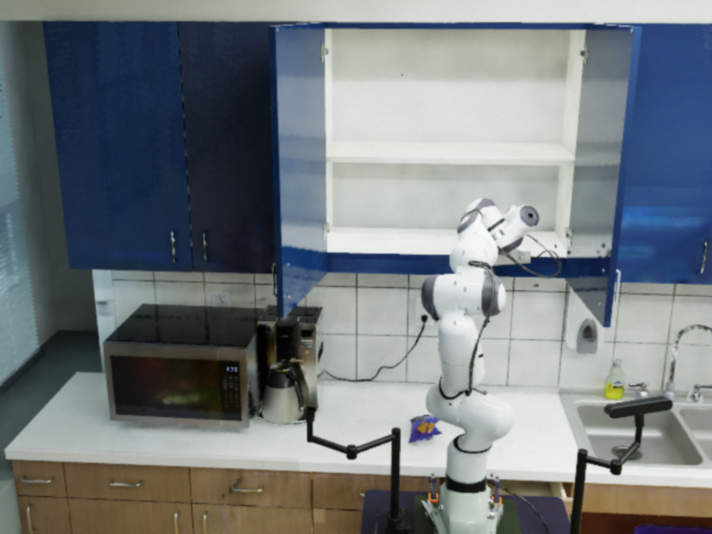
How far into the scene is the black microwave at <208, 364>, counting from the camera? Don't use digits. Two hundred eighty-two centimetres.
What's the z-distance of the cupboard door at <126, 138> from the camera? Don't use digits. Two hundred sixty-nine centimetres.
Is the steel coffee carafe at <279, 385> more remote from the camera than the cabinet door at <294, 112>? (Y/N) Y.
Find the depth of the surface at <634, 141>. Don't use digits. Two hundred fifty-eight centimetres.
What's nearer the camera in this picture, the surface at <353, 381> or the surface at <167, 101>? The surface at <167, 101>.
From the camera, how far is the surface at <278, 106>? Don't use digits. Two hundred twenty-three centimetres.
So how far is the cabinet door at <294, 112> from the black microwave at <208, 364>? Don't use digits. Ninety-seven centimetres.
